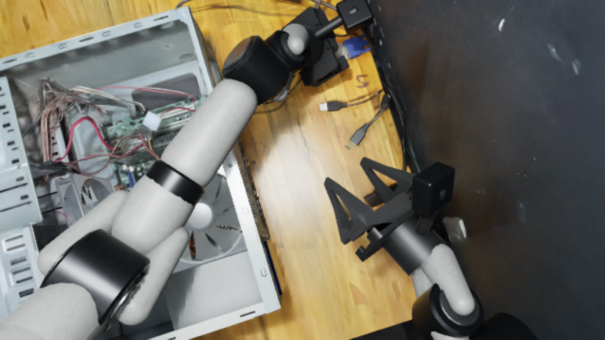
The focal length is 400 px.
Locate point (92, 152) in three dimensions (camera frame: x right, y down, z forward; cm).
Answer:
(-36.1, -3.0, 68.3)

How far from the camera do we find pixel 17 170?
21.39 inches

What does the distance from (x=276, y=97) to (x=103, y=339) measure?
48.2cm

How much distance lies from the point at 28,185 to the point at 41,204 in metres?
0.117

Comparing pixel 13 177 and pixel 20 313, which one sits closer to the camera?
pixel 20 313

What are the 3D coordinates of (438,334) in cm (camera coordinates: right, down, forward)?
(13.5, 16.4, 39.7)

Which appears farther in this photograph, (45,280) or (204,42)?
(204,42)

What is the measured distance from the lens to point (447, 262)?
41.5cm

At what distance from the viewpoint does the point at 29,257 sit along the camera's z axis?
1.647ft

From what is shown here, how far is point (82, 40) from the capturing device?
52.6cm

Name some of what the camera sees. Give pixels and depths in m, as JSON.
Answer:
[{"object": "black power cord", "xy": [403, 149], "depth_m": 0.682}]

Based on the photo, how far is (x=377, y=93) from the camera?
695 mm

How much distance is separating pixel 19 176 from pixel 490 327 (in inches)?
23.96

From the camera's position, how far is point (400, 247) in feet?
1.446

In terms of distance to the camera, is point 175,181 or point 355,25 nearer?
point 175,181

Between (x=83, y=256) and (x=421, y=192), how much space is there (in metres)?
0.316

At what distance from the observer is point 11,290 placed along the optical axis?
503mm

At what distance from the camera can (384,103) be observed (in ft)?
2.230
